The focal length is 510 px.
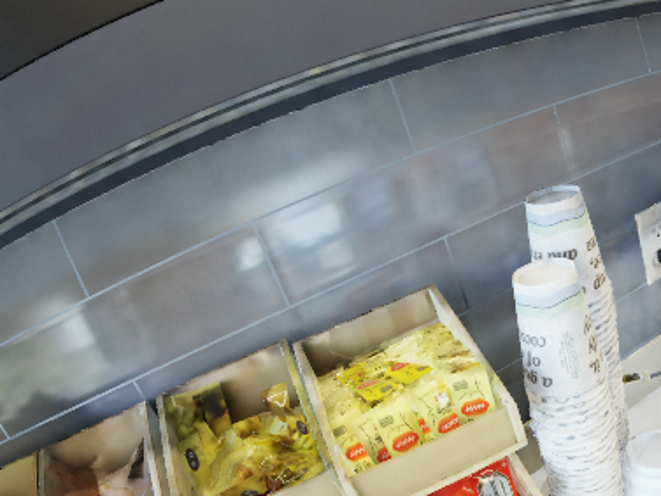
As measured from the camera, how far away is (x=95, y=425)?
1.744 ft

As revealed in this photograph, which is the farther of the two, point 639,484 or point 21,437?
point 21,437

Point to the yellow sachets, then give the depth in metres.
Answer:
(248, 446), 0.473 metres

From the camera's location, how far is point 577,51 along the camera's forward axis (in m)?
0.589

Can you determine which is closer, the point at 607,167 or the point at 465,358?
the point at 465,358

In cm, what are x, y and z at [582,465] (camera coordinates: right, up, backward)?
(25.0, -22.3, -43.6)

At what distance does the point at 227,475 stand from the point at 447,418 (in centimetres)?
21.9

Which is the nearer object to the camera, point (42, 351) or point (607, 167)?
point (42, 351)

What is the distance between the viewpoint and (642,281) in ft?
2.198

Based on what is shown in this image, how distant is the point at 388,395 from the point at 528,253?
0.294m

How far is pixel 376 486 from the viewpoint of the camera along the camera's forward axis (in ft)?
1.317

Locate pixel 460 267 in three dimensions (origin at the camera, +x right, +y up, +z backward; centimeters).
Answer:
(15.8, -2.3, -60.4)

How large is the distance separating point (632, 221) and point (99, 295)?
2.337ft

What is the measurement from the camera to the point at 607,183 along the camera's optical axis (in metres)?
0.629

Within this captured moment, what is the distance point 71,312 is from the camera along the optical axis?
523mm

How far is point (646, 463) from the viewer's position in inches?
18.07

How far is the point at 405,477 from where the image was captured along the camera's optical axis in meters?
0.403

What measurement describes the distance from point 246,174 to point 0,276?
309 mm
